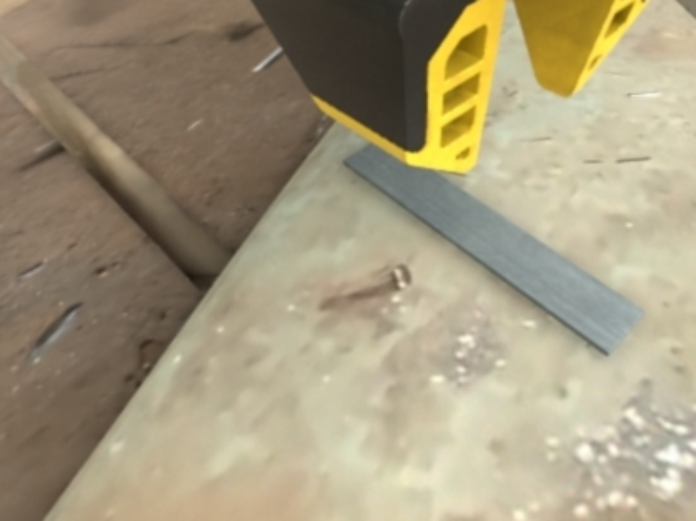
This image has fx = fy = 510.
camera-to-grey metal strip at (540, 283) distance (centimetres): 18.3
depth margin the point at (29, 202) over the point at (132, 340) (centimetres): 9.5
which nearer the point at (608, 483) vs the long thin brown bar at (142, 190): point at (608, 483)
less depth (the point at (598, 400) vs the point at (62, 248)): point at (598, 400)
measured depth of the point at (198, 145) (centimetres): 40.8
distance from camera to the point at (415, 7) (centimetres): 8.3
